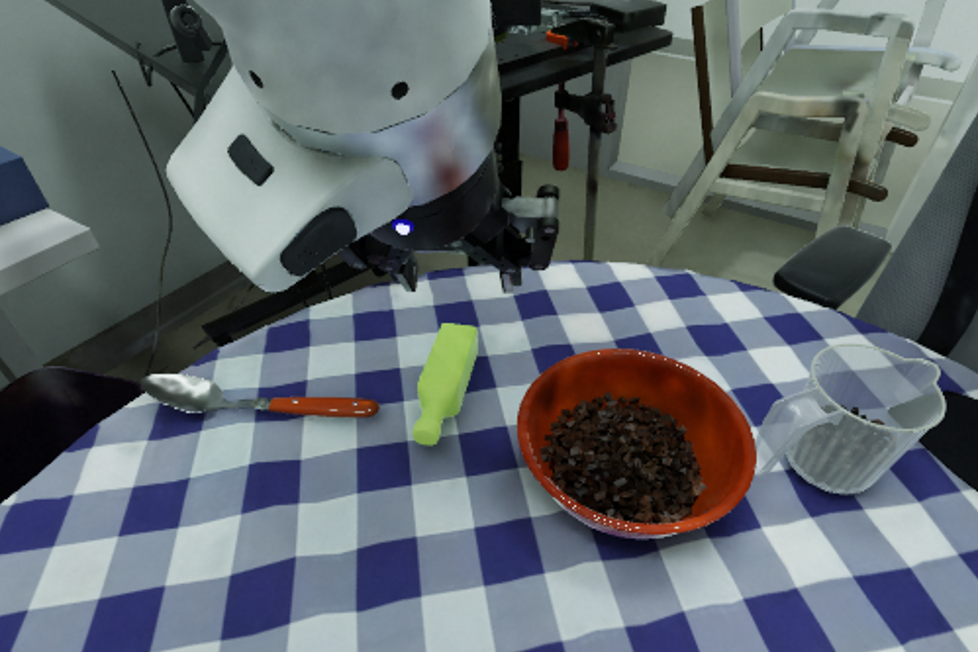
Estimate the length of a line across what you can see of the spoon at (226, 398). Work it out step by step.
Actual size ≈ 18.4 cm
Edges: (143, 388), (366, 417)
Size in pixels = √((366 - 143)² + (417 - 388)²) = 225 px
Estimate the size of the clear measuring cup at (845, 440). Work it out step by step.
Actual size ≈ 11.1 cm
Edges: (834, 493), (868, 344)
Size in pixels = √((868 - 834)² + (493 - 344)²) = 153 px
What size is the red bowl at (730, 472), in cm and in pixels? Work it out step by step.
Actual size ≈ 16.0 cm
Edges: (519, 443), (754, 443)
Size in pixels = 754 - 519 = 235 px
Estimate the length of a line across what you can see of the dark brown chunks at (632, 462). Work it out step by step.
Actual size ≈ 11.7 cm
Edges: (555, 421), (697, 497)
Size in pixels = √((697 - 555)² + (497 - 421)²) = 161 px
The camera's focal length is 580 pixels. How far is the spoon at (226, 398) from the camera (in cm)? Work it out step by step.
Distance from the camera = focal length · actual size / size in pixels = 580 · 18.4 / 225 = 47.4 cm
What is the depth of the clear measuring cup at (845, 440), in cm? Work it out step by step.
Distance from the camera = focal length · actual size / size in pixels = 580 · 11.1 / 153 = 42.1 cm
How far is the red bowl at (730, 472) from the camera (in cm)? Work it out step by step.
Distance from the camera = focal length · actual size / size in pixels = 580 · 16.0 / 235 = 39.5 cm
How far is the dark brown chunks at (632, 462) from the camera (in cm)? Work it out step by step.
Distance from the camera = focal length · actual size / size in pixels = 580 · 11.7 / 161 = 42.1 cm
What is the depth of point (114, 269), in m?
1.50
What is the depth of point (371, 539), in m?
0.40
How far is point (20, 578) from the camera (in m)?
0.38
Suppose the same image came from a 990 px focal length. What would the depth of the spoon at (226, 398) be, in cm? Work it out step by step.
Distance from the camera = focal length · actual size / size in pixels = 990 · 18.4 / 225 = 81.0 cm
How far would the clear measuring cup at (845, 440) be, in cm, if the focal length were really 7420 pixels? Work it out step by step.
Distance from the camera = focal length · actual size / size in pixels = 7420 · 11.1 / 153 = 538.3 cm
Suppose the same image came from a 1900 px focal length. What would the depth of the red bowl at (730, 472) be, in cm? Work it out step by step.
Distance from the camera = focal length · actual size / size in pixels = 1900 · 16.0 / 235 = 129.4 cm
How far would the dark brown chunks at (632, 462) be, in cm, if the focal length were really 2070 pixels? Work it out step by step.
Distance from the camera = focal length · actual size / size in pixels = 2070 · 11.7 / 161 = 150.4 cm
